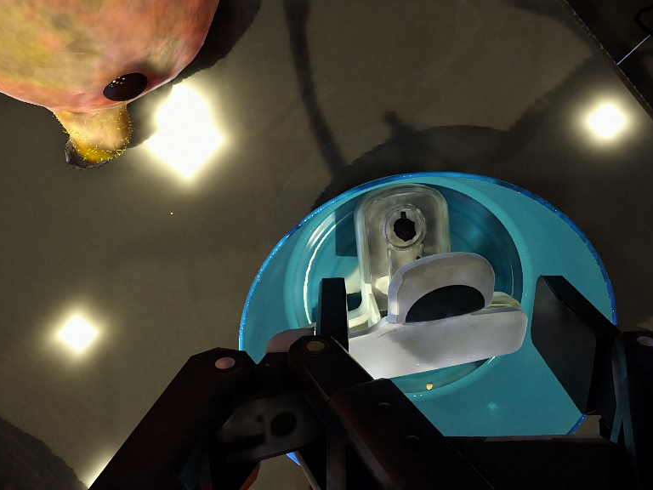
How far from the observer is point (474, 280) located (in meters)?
0.164

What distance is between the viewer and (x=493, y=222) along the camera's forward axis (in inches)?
8.31

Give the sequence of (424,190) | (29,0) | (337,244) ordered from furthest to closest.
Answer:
1. (337,244)
2. (424,190)
3. (29,0)

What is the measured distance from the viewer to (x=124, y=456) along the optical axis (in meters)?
0.088

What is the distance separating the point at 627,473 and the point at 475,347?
121 mm

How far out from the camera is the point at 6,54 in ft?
0.436

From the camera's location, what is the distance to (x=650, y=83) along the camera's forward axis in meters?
1.080

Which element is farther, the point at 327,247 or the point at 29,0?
the point at 327,247

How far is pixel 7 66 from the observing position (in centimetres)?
13.6

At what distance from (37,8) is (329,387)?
104 mm

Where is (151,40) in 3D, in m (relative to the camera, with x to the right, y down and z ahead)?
(-0.044, -0.051, 0.142)

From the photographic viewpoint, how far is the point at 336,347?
0.117m

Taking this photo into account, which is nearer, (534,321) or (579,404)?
(579,404)

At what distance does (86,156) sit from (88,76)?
41mm

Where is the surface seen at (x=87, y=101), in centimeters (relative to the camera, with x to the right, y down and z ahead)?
(-6.4, -3.8, 15.1)

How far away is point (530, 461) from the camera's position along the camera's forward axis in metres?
0.090

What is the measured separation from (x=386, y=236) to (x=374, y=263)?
0.44 inches
